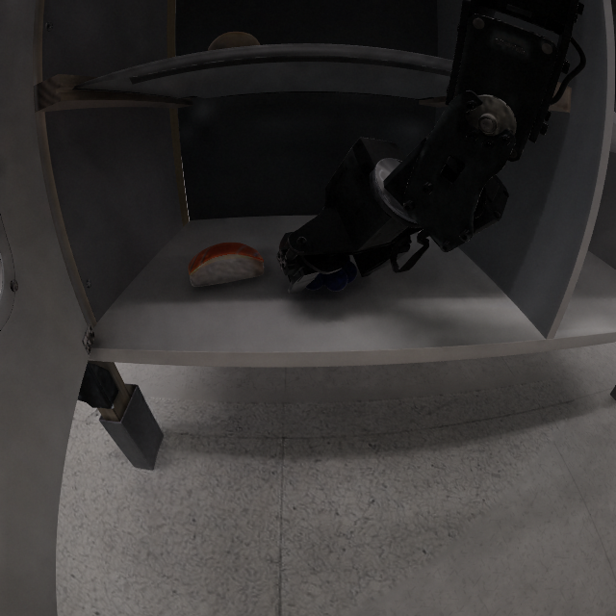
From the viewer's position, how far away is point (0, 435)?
0.218 feet

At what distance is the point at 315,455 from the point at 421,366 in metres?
0.18

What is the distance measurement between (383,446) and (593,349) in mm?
429

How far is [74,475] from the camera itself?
23.0 cm

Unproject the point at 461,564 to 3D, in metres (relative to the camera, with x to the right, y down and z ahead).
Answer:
(0.124, 0.206, 0.175)

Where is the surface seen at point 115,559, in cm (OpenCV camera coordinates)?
(-16.0, 21.0, 17.0)

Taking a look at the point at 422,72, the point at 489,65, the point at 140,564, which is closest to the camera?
the point at 489,65

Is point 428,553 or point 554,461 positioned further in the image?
point 554,461

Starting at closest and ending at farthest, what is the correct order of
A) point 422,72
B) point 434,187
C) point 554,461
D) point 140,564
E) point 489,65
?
1. point 489,65
2. point 434,187
3. point 422,72
4. point 140,564
5. point 554,461

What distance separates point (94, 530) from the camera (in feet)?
0.62

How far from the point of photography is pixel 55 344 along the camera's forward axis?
0.13 metres

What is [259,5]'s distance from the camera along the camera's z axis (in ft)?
0.82

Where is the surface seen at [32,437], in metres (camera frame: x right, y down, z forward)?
(-0.112, 0.052, 0.086)

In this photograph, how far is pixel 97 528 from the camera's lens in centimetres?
19.0

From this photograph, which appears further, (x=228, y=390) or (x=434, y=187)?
(x=228, y=390)

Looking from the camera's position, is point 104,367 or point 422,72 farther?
point 104,367

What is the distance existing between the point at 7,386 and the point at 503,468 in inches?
14.76

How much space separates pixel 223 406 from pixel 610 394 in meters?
0.53

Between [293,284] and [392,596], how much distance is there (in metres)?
0.24

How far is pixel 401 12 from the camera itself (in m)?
0.25

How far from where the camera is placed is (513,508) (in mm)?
207

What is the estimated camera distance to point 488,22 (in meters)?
0.06
